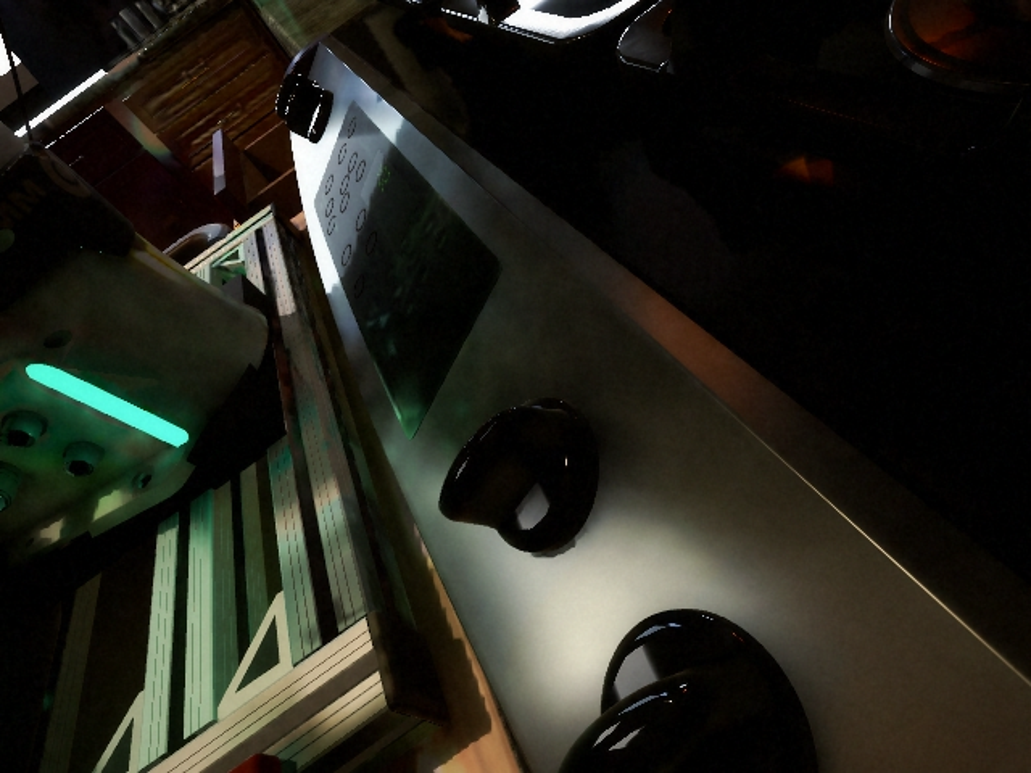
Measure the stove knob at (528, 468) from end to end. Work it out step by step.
Actual size ~ 4.5 cm
Edges: (499, 536), (559, 399)
Apparent size = sqrt((559 - 499)**2 + (536 - 399)**2) = 150 px
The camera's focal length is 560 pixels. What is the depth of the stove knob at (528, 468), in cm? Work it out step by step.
Distance from the camera = focal length * actual size / apparent size = 560 * 4.5 / 150 = 16.8 cm
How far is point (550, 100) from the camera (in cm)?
27.0
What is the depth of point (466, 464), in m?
0.152
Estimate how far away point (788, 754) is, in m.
0.097
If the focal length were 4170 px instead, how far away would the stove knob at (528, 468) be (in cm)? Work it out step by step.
Distance from the camera = focal length * actual size / apparent size = 4170 * 4.5 / 150 = 125.1 cm
